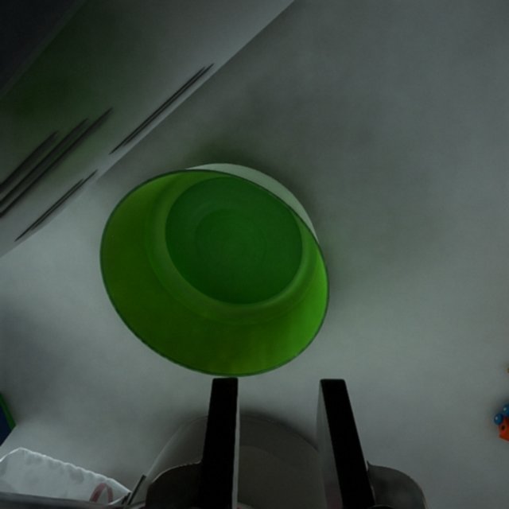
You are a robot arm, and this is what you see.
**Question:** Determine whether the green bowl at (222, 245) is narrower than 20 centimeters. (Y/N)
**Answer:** Y

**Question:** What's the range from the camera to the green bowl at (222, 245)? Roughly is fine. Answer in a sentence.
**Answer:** The green bowl at (222, 245) appears at a camera distance of 28 centimeters.

